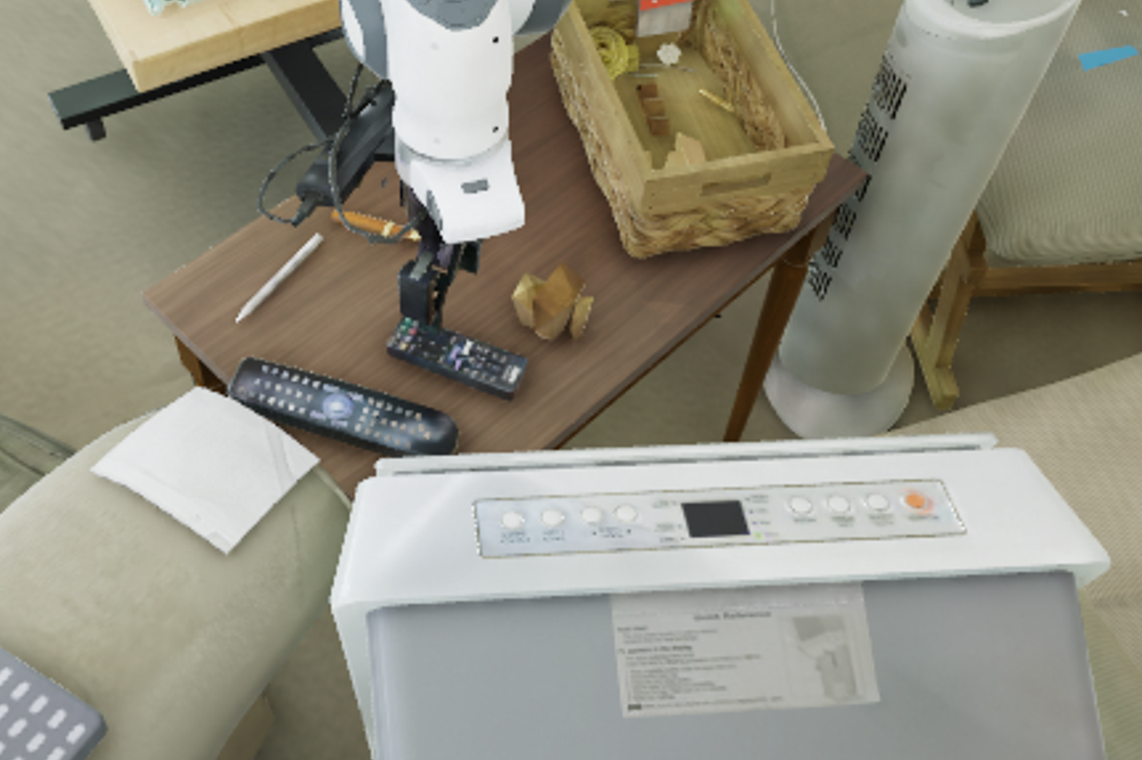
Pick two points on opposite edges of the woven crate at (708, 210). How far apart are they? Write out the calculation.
Real size ≈ 21.7 cm
Opposite edges: (585, 146), (783, 61)
Size in the image = √((783 − 585)² + (146 − 61)²) = 215 px
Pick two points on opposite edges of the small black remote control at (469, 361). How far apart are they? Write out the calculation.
Real size ≈ 13.2 cm
Opposite edges: (392, 331), (521, 381)
Size in the image = √((521 − 392)² + (381 − 331)²) = 138 px
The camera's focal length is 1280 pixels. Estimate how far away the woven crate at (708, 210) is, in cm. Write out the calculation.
Distance from the camera = focal length × real size ÷ size in the image = 1280 × 21.7 ÷ 215 = 129.2 cm
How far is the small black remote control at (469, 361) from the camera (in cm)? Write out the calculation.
Distance from the camera = focal length × real size ÷ size in the image = 1280 × 13.2 ÷ 138 = 122.4 cm
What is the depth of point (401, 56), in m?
0.894
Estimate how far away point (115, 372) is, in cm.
190.1
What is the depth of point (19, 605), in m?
0.918
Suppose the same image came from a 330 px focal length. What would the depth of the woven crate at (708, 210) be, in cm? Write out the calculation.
Distance from the camera = focal length × real size ÷ size in the image = 330 × 21.7 ÷ 215 = 33.3 cm
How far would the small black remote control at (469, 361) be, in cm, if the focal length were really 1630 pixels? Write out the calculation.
Distance from the camera = focal length × real size ÷ size in the image = 1630 × 13.2 ÷ 138 = 155.9 cm
